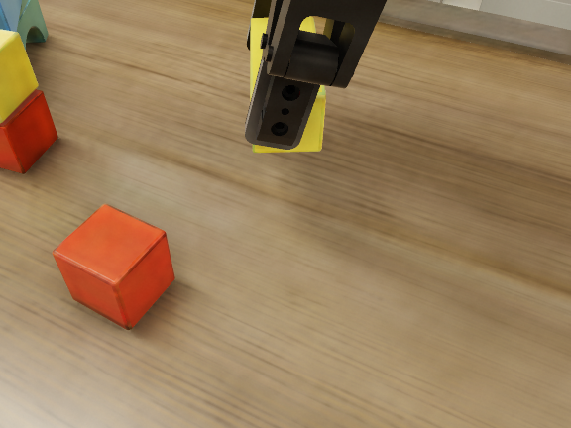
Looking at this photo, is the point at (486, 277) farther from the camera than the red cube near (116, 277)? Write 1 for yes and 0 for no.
1
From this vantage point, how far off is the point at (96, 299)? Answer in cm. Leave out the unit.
19.3
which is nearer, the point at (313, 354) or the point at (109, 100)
point at (313, 354)
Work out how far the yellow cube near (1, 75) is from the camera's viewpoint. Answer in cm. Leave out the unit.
22.5
